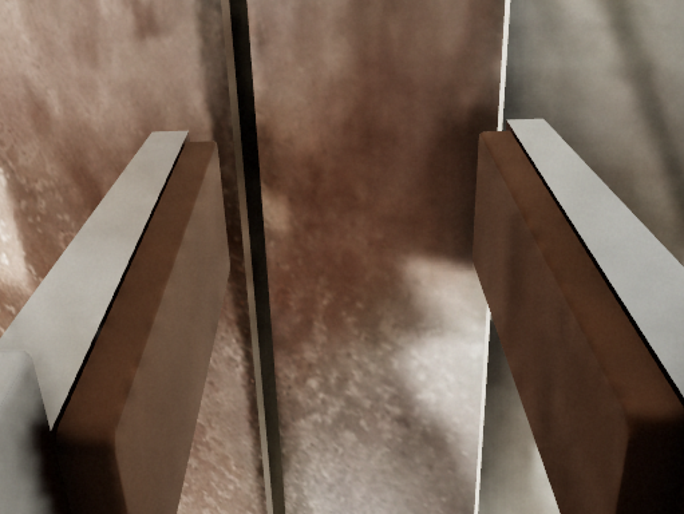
> Where along the depth axis is pixel [208, 59], counting from the camera, in millimetres?
120
> Nearer to camera: pixel [131, 189], or pixel [56, 176]?
pixel [131, 189]
> Is pixel [545, 135] in front of pixel [438, 225], as seen from the camera? (Y/N)
Y
> What is the depth value of pixel [14, 200], in millimetres?
156
> What's the distance to pixel [113, 83] from the camera position, in millimetres?
131
